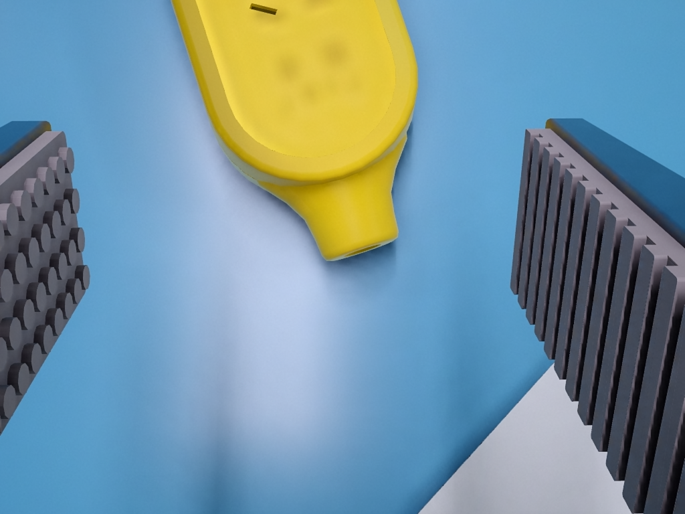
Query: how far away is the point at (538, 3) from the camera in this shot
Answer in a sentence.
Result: Looking through the camera, the point at (538, 3) is about 0.240 m away.
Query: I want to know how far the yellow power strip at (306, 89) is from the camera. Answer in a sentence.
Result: The camera depth at the yellow power strip at (306, 89) is 0.205 m.
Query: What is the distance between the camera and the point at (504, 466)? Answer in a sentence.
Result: The range from the camera to the point at (504, 466) is 0.223 m.
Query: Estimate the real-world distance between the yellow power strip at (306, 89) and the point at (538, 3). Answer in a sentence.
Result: The yellow power strip at (306, 89) and the point at (538, 3) sit about 0.085 m from each other.
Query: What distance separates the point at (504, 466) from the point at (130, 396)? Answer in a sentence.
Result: A string stretched from the point at (504, 466) to the point at (130, 396) would measure 0.109 m.
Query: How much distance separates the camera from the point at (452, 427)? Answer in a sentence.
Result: The range from the camera to the point at (452, 427) is 0.229 m.
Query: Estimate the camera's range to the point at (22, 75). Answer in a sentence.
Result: Looking through the camera, the point at (22, 75) is about 0.234 m away.
